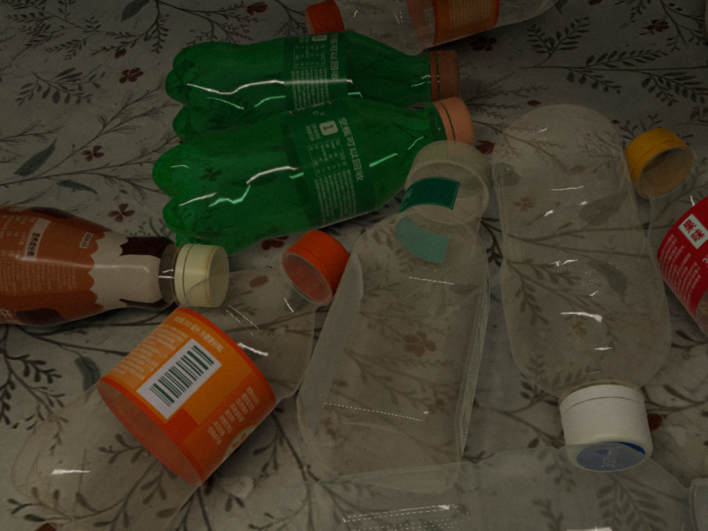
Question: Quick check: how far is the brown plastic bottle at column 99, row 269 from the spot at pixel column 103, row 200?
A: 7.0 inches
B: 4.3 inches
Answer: B: 4.3 inches

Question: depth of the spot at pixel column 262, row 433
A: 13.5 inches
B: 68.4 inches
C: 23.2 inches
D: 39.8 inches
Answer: A: 13.5 inches

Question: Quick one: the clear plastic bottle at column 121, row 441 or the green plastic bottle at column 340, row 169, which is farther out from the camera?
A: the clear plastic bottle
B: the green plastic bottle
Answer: B: the green plastic bottle

